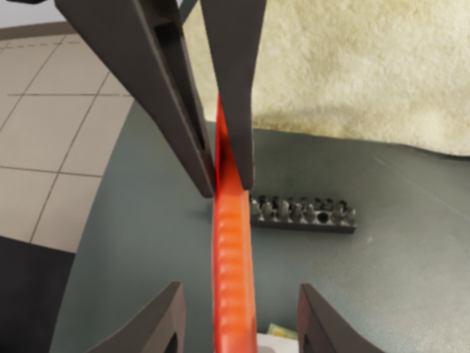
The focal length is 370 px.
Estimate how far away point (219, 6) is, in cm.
8.0
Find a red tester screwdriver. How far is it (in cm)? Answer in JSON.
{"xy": [240, 339], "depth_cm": 9.2}
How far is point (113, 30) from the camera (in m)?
0.081
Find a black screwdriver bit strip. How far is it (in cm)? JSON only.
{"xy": [335, 216], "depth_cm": 22.1}
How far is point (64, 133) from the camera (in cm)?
126.8
